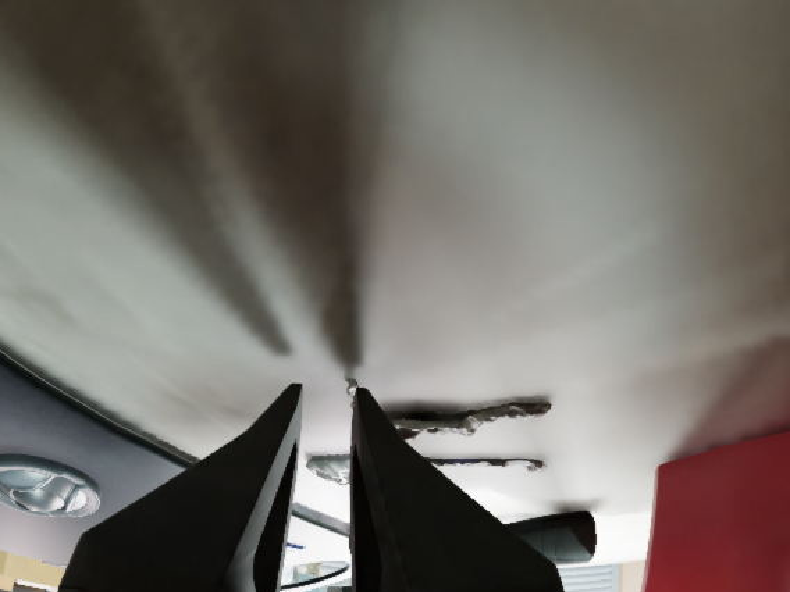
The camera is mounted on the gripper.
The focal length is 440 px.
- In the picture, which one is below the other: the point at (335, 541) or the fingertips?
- the point at (335, 541)
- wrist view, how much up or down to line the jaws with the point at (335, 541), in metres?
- down: 0.347 m
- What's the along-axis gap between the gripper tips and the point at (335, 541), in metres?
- about 0.163 m
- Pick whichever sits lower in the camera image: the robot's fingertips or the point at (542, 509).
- the point at (542, 509)
